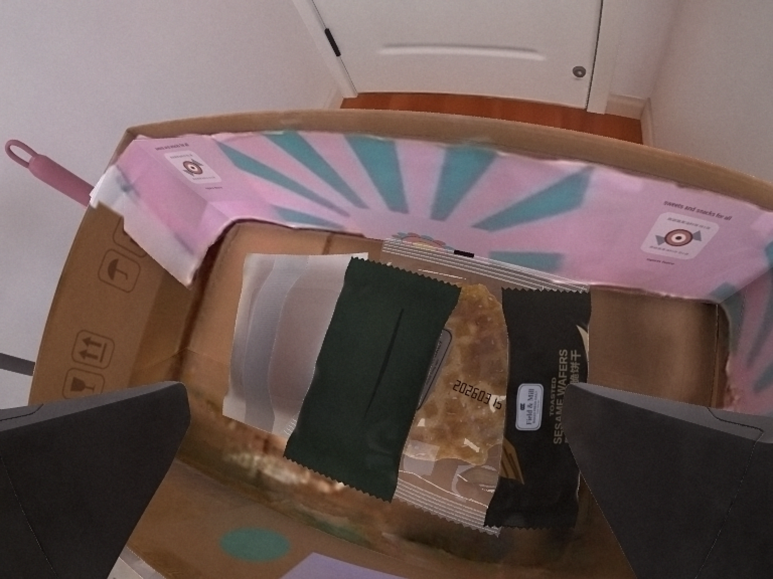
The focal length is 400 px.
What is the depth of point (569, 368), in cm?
14.2
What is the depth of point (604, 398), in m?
0.065
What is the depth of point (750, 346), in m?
0.119
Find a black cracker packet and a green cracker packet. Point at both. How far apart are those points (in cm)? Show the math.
Black cracker packet: pixel (534, 327), depth ≈ 15.1 cm
Green cracker packet: pixel (361, 413), depth ≈ 15.2 cm
Offset across the image ≈ 7.6 cm
Depth offset = 15.2 - 15.1 = 0.1 cm
Distance = sqrt(offset across the image^2 + depth offset^2) = sqrt(7.6^2 + 0.1^2) = 7.6 cm
